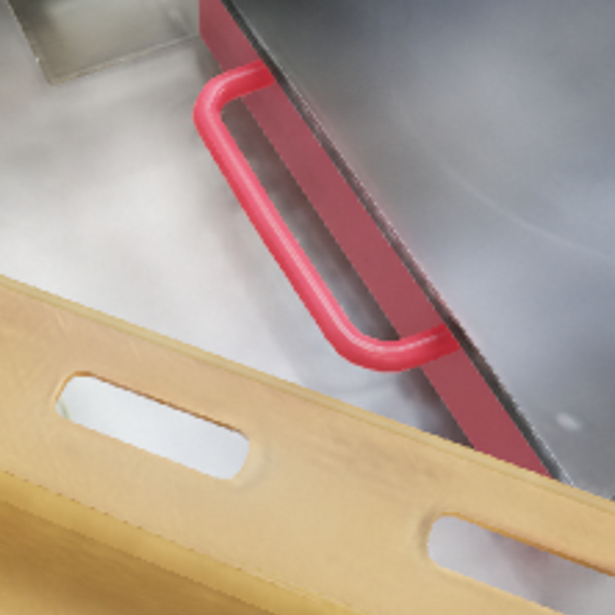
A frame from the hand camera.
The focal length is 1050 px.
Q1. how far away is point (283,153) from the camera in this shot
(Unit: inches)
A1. 16.3 inches.

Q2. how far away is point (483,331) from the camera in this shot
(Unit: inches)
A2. 12.7 inches.

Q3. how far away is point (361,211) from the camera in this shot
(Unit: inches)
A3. 14.5 inches.

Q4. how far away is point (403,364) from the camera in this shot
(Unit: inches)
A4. 13.1 inches.

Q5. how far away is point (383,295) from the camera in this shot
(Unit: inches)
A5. 14.9 inches.

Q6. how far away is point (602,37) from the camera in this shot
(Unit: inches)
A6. 15.3 inches.

